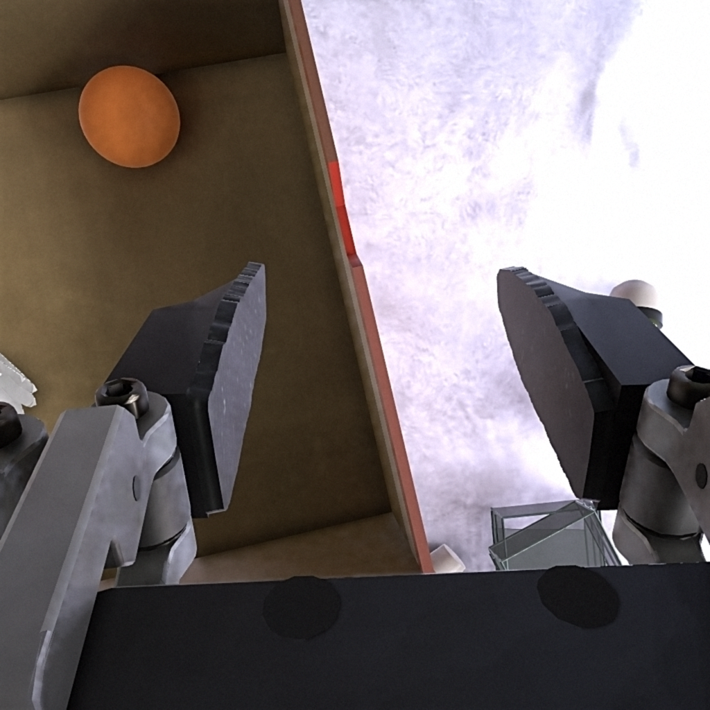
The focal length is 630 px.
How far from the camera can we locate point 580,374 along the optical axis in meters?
0.084

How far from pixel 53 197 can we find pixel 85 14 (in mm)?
80

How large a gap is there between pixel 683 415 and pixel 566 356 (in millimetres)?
23

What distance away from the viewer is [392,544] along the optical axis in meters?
0.215

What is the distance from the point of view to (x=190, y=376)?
0.081 metres

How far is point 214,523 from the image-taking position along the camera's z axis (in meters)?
0.276

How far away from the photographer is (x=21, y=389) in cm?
26.7

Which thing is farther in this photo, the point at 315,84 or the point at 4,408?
the point at 315,84

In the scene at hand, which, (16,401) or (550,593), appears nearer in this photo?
(550,593)

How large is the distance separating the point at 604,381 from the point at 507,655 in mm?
49

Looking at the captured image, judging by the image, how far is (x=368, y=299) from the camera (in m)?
0.175

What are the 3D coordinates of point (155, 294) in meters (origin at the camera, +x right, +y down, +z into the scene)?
(-0.089, -0.027, 0.283)

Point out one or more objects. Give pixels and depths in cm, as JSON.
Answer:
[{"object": "orange ball", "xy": [120, 123], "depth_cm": 24.8}]

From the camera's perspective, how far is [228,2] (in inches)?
9.92

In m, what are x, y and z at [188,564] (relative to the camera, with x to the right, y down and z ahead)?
(-0.021, 0.027, 0.080)

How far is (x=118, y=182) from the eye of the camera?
286 millimetres

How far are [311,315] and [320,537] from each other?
0.096 metres

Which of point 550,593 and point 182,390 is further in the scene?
point 182,390
